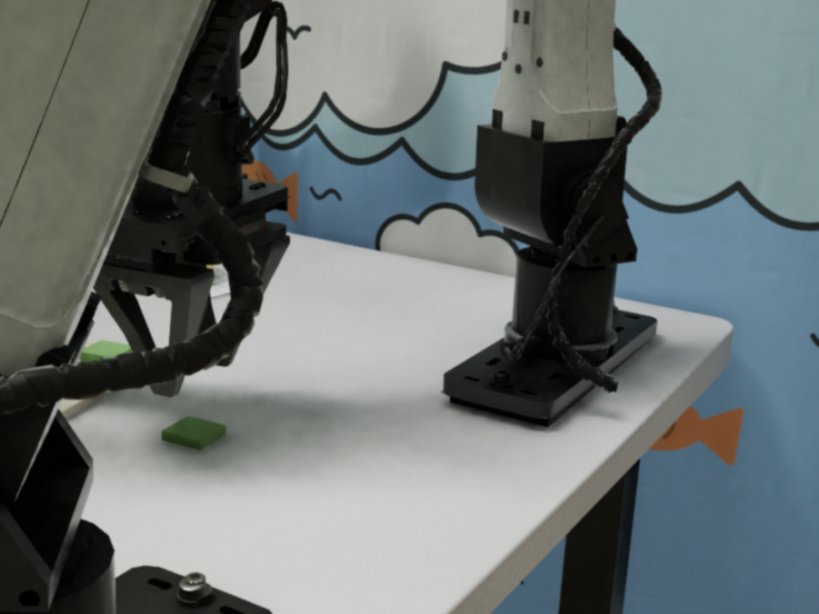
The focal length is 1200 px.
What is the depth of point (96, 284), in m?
0.599
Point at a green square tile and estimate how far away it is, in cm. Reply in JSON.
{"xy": [201, 438], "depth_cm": 63.1}
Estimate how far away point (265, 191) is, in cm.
62.9
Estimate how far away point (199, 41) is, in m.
0.329
